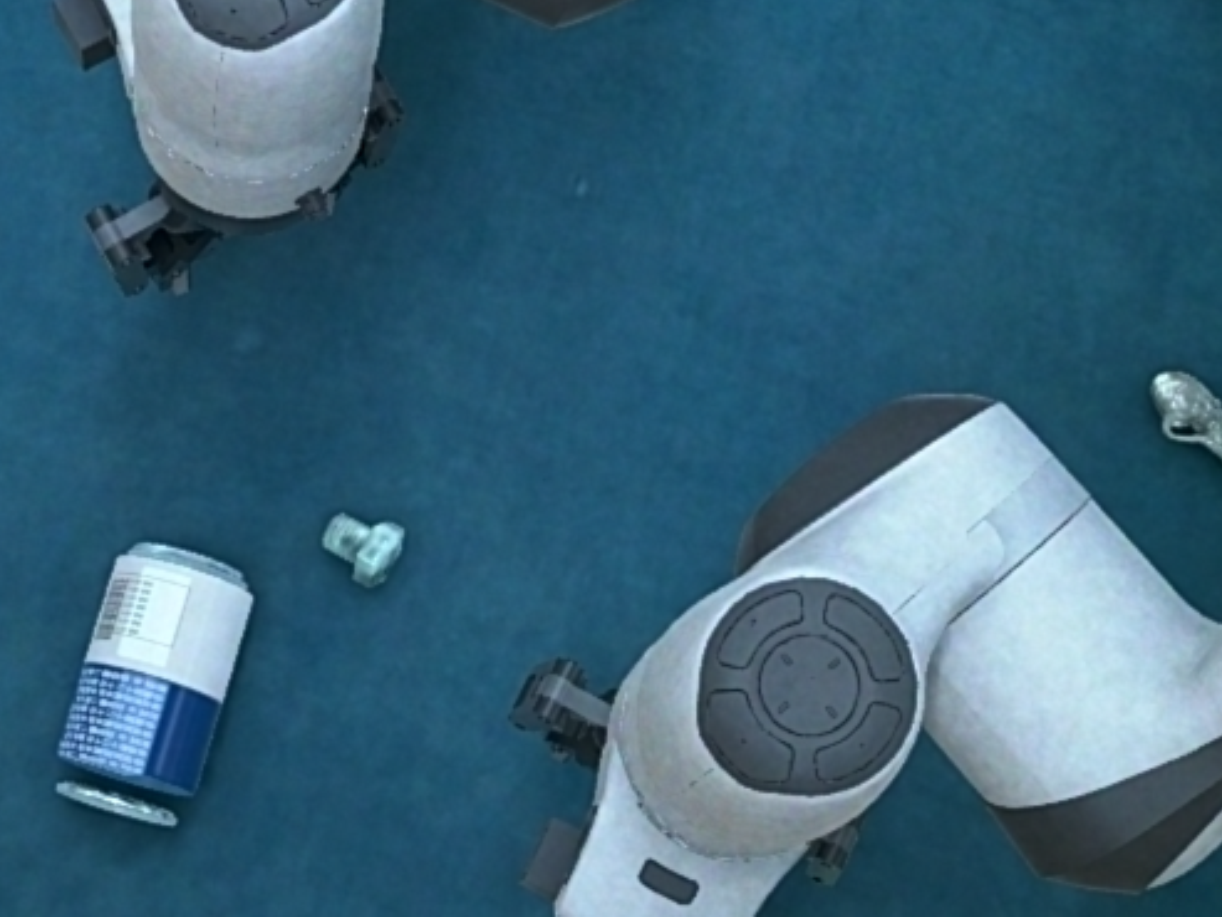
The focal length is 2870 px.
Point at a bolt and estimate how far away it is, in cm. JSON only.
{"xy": [353, 539], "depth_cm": 130.5}
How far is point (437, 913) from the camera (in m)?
1.278
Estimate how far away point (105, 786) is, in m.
1.287
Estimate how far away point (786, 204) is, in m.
1.382
